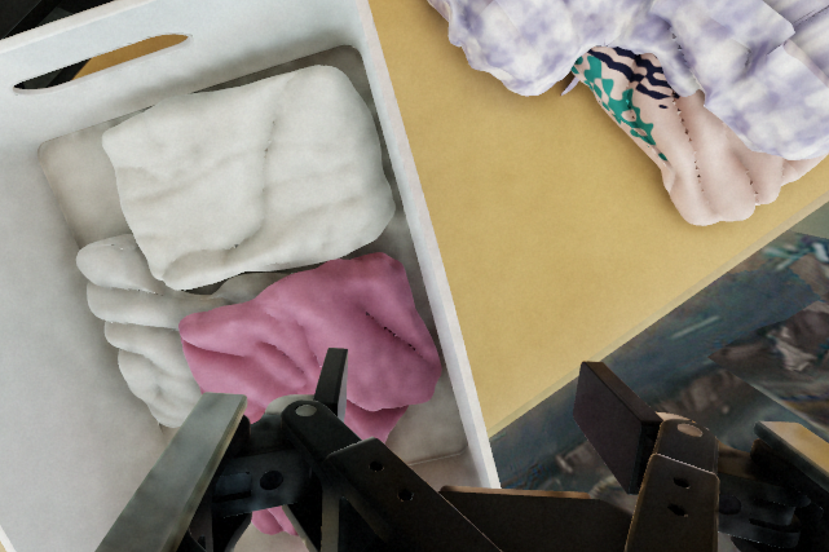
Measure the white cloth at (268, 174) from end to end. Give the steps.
True size ≈ 17.8 cm
Edges: (121, 206), (381, 150)
Apparent size = √((381 - 121)² + (206 - 150)²) = 266 px
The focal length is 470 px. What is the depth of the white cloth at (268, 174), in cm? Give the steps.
Distance = focal length · true size / apparent size = 470 · 17.8 / 266 = 31.5 cm
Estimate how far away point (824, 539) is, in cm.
9.9
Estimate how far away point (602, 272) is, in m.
0.39
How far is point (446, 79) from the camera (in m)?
0.35
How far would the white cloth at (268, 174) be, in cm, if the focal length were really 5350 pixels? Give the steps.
Distance = focal length · true size / apparent size = 5350 · 17.8 / 266 = 358.0 cm
